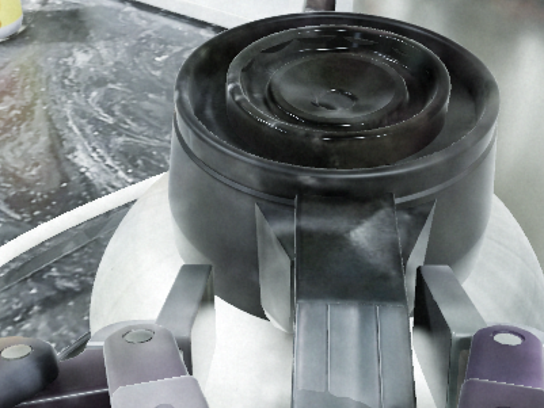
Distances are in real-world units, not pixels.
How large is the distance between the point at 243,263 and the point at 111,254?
2.73 inches

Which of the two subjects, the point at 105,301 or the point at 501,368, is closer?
the point at 501,368

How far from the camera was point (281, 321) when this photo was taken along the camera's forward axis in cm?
16.3

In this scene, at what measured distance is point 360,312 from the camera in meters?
0.129

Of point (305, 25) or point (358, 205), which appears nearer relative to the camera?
point (358, 205)

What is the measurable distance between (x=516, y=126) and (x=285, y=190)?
0.494 ft

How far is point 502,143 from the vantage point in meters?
0.274

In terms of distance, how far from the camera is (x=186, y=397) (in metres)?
0.083

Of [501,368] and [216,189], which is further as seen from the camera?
[216,189]

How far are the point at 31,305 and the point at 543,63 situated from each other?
282 mm

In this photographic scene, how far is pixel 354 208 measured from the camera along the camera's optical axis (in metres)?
0.150

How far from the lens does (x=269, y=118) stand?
165 mm

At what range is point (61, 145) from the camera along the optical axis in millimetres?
481

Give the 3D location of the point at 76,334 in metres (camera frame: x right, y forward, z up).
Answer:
(-0.103, 0.344, -0.069)

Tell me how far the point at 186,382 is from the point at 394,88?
120mm

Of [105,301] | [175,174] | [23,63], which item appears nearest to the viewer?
[175,174]

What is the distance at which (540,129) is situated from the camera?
0.260 meters

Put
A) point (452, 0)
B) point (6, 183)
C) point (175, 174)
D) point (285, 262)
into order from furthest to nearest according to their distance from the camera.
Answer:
point (6, 183), point (452, 0), point (175, 174), point (285, 262)

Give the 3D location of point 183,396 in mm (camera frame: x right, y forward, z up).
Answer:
(-11, 84, -25)

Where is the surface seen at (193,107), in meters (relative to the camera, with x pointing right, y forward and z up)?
(-0.022, 0.186, 0.027)

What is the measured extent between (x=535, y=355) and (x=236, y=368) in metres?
0.092

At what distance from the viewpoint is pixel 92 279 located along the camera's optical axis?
37.6 cm

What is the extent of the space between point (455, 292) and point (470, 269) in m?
0.058
